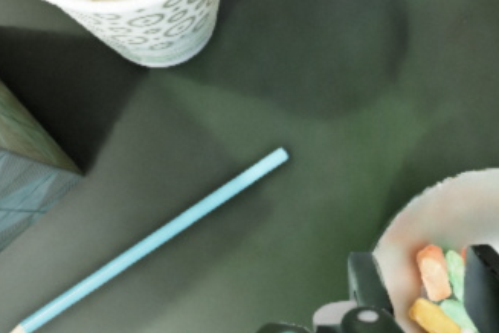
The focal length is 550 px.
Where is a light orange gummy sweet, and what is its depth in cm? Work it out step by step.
Position in the image: (440, 284)
Endpoints: (427, 246), (443, 299)
Size in pixels = sqrt((443 - 427)**2 + (299 - 246)**2) = 55 px
True size ~ 3.0 cm
Depth = focal length * true size / size in pixels = 550 * 3.0 / 55 = 30.0 cm
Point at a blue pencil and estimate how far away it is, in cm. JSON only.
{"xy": [106, 274], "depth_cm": 27.6}
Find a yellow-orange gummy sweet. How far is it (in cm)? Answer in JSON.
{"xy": [443, 323], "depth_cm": 28.3}
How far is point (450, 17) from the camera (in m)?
0.292
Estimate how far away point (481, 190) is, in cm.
26.1
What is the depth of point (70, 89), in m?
0.281
